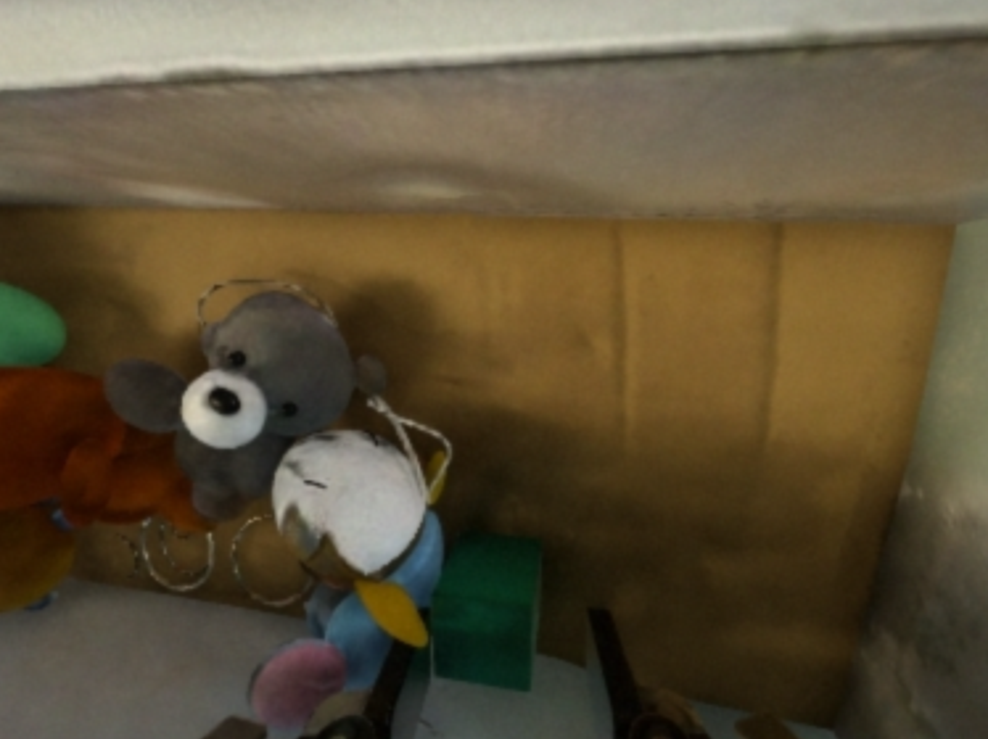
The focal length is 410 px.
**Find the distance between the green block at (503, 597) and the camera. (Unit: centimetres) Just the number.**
11.5

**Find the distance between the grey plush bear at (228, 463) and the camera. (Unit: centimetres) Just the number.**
10.9

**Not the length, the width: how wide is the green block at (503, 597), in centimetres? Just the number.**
3.1

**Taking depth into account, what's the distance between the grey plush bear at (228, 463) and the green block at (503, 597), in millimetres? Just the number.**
84

